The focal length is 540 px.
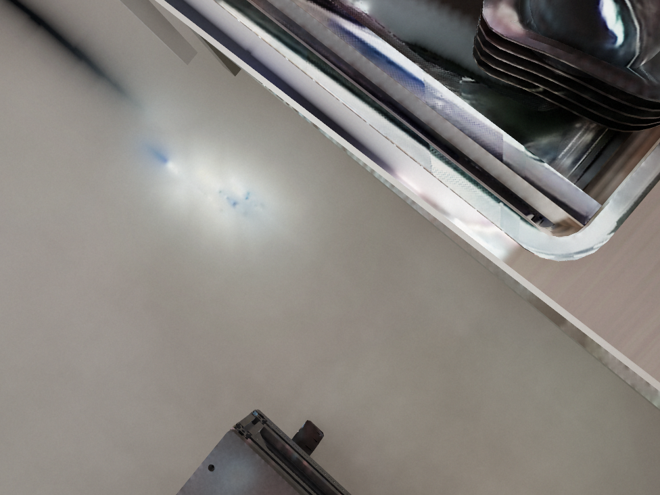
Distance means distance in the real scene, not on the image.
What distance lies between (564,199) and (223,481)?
64.8 centimetres

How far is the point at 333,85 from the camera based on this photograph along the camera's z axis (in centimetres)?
33.6

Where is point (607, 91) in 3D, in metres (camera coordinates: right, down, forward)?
(0.135, -0.076, 0.266)

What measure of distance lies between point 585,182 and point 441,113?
0.105 metres

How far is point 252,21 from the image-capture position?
348 millimetres

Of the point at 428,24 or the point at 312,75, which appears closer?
the point at 312,75

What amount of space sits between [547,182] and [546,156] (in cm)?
4.7

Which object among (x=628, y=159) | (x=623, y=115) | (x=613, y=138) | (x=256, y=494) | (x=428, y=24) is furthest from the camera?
(x=256, y=494)

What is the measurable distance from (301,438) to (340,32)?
2.739 ft

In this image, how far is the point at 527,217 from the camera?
1.146 feet

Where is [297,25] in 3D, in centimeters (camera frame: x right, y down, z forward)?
(-2.3, -15.7, 38.3)

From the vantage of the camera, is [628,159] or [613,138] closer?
[628,159]

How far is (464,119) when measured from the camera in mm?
321

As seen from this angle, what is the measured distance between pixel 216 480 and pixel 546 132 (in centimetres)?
65.5

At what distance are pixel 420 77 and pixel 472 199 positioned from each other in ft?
0.262

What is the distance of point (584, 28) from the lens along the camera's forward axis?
0.257 metres

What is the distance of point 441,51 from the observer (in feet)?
1.199

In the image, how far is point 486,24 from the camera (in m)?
0.278

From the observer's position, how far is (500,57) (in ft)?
0.938

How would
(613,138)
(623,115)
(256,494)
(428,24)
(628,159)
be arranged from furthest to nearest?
(256,494)
(428,24)
(613,138)
(628,159)
(623,115)

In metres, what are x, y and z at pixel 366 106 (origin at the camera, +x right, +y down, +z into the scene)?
(0.023, -0.086, 0.332)

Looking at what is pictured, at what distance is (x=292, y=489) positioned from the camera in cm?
75.4

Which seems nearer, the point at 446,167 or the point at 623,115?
the point at 623,115
